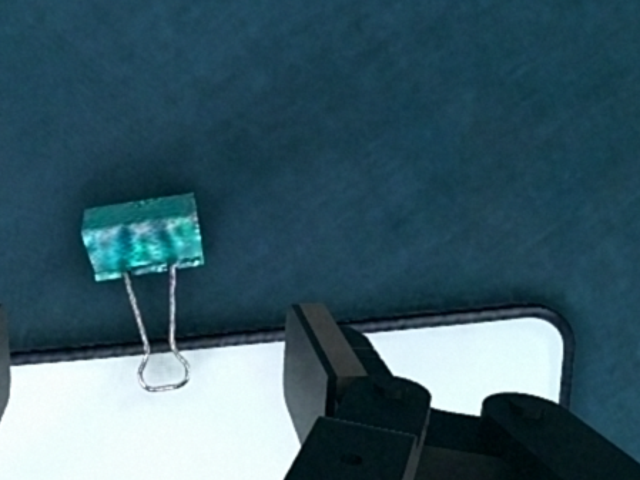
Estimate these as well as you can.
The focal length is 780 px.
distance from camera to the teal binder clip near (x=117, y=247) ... 213 mm.
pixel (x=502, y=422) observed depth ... 115 mm.
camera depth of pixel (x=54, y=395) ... 227 mm.
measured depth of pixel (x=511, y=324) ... 249 mm.
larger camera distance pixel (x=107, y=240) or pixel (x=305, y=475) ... Pixel (x=107, y=240).
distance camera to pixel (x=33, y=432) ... 229 mm.
